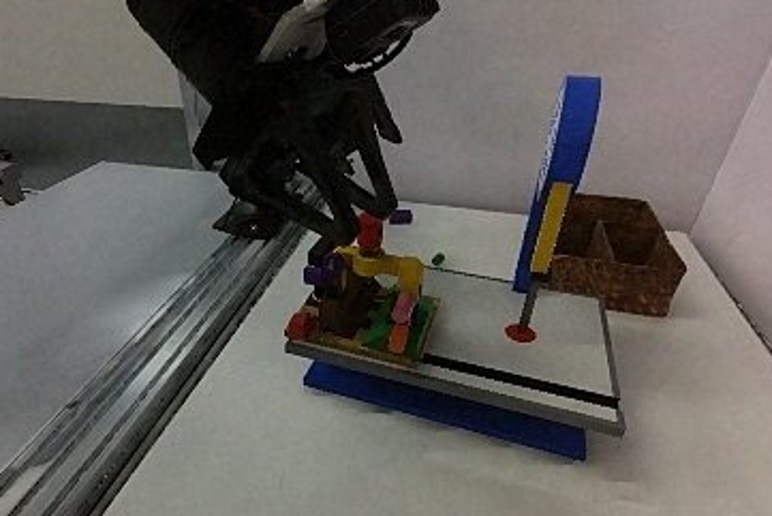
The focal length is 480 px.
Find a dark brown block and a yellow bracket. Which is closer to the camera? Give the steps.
Dark brown block: at (360, 298), depth: about 56.8 cm
Yellow bracket: at (407, 283), depth: about 48.4 cm
Compare the depths: 48.4 < 56.8
Closer: yellow bracket
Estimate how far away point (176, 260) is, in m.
0.81
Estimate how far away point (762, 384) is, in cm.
58.4
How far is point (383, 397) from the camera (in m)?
0.55
